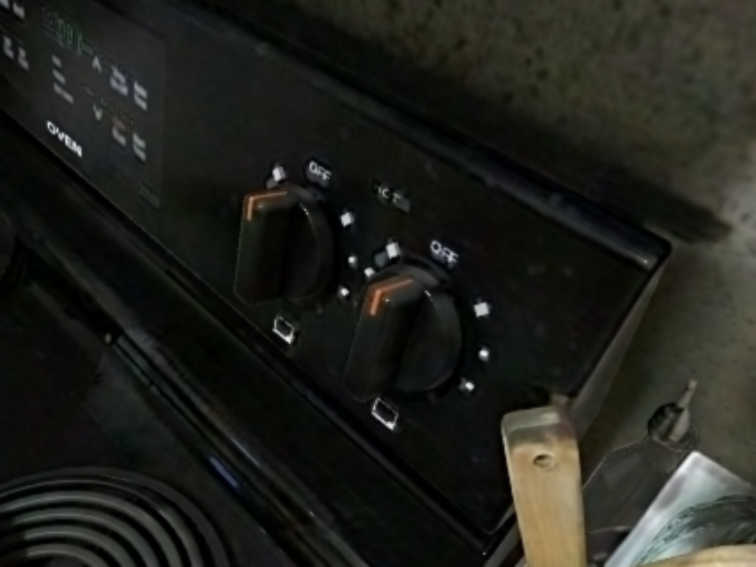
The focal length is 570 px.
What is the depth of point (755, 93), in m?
0.22
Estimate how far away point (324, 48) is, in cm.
37.0
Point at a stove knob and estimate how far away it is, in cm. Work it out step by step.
Pixel: (406, 339)
Opposite edges: (397, 387), (418, 267)
Size in the image = √((418 - 397)² + (387 - 267)²) = 122 px
True size ≈ 5.2 cm
Depth = focal length × true size / size in the image = 570 × 5.2 / 122 = 24.3 cm
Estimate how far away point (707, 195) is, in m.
0.25
